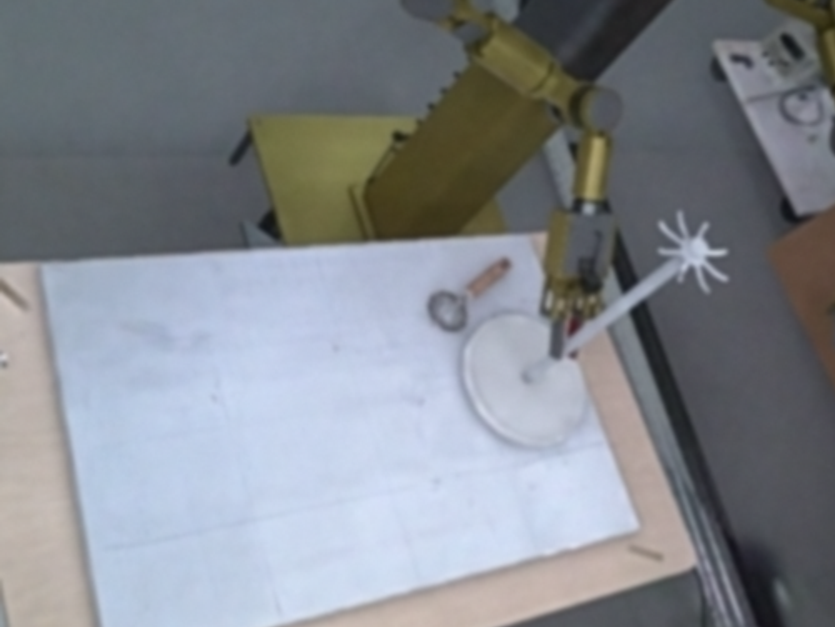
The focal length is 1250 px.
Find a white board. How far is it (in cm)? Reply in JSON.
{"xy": [230, 454], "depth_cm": 158.1}
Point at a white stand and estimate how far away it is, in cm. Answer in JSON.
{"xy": [524, 372], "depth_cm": 187.1}
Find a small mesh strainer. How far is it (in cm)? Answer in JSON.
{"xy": [474, 292], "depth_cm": 190.6}
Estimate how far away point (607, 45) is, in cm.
191.7
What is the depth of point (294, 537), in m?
1.570
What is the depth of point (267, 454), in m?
1.609
